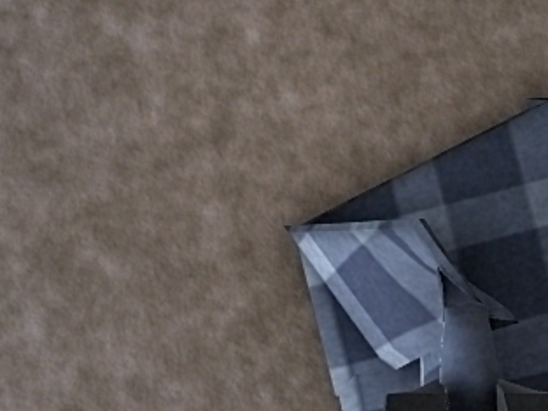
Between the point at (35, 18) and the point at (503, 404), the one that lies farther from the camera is the point at (35, 18).
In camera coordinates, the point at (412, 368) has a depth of 0.293 meters.
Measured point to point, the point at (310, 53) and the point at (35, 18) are 0.088 meters apart.
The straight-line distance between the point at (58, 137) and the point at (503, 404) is 0.181 meters.
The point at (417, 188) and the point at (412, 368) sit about 0.055 meters from each other.
